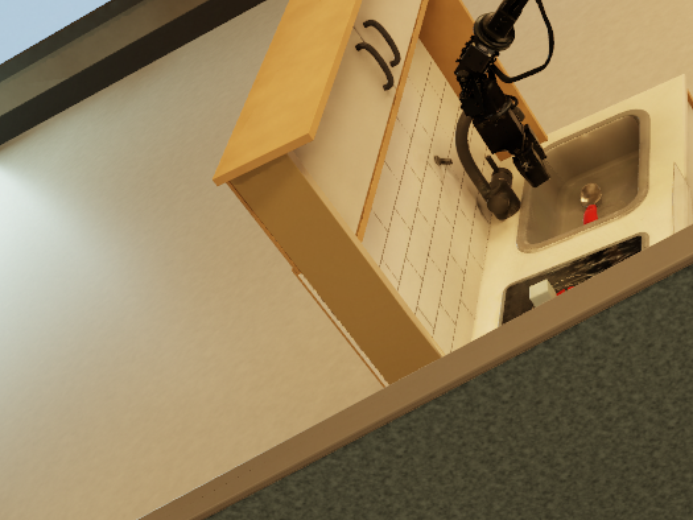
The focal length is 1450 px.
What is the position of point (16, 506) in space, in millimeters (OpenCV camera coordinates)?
(-760, 567, 3342)

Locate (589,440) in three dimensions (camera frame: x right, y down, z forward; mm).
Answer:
(217, 161, 1290)

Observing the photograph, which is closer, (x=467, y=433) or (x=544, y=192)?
(x=467, y=433)

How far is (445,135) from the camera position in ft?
6.28

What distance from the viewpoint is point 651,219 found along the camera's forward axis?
1720 mm

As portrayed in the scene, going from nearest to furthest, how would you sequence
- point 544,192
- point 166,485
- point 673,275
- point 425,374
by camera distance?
point 673,275, point 425,374, point 544,192, point 166,485

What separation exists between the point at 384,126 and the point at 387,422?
0.43 meters

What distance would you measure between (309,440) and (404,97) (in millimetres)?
656

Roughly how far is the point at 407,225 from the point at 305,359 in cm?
140.5

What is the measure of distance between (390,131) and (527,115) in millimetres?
446

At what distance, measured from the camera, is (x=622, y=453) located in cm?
129.8

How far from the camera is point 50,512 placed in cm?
322.1

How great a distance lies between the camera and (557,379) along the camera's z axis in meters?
1.26

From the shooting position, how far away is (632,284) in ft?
3.96

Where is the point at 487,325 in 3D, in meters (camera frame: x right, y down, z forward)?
(0.170, 0.079, 1.751)

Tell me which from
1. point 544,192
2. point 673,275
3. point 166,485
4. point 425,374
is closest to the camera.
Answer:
point 673,275

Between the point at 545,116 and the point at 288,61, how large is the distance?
1.86m

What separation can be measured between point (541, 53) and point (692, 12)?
421 millimetres

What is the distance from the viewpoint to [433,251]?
1.75m

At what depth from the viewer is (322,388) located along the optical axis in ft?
9.68

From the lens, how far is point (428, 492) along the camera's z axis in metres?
1.32

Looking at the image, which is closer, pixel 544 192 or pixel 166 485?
pixel 544 192
